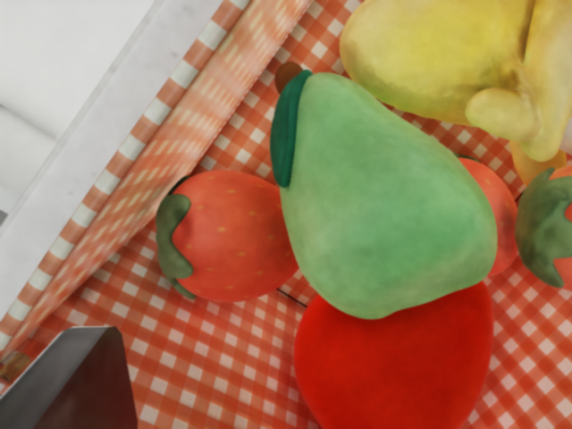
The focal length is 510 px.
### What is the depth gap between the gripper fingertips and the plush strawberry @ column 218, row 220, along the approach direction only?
I'd say 9.0 centimetres.

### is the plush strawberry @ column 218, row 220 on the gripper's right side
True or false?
false

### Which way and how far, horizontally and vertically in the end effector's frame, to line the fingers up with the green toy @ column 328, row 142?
The gripper should go 0.9 centimetres left and 1.9 centimetres up.

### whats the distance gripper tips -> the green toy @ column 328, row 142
Around 6.9 centimetres, I'd say.

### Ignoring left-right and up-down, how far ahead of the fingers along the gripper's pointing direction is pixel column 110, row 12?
About 28.6 centimetres.

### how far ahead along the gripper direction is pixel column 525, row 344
About 10.6 centimetres.

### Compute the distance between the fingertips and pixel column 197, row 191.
It's 11.4 centimetres.

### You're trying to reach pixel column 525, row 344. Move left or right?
Confirmed: right.

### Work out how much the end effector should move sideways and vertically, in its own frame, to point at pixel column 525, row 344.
The sideways and vertical offset from the gripper's axis to pixel column 525, row 344 is 7.0 centimetres right and 7.4 centimetres down.

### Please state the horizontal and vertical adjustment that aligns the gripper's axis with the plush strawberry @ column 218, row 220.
In gripper coordinates, pointing the fingers straight at the plush strawberry @ column 218, row 220 calls for a shift of 4.8 centimetres left and 1.3 centimetres down.

